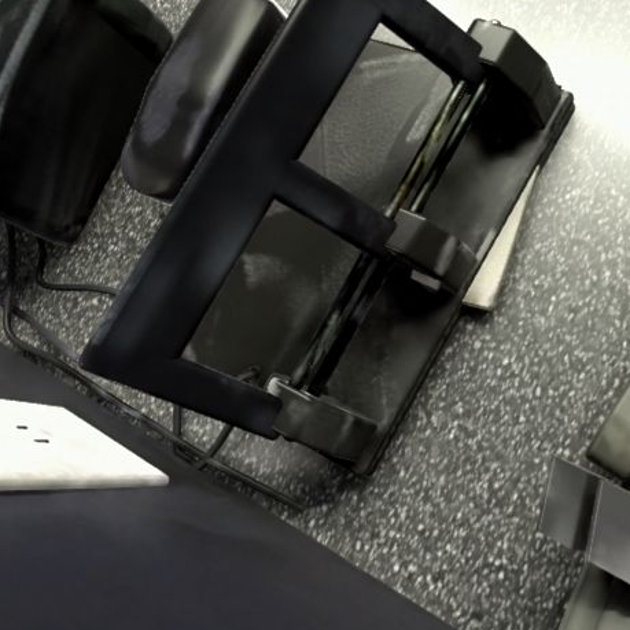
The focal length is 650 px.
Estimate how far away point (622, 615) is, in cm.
25.0
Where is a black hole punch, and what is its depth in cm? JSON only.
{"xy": [328, 271], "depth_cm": 38.3}
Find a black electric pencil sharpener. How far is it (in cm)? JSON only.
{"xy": [3, 107], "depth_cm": 37.9}
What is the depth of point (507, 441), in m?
0.346
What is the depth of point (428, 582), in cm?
34.0
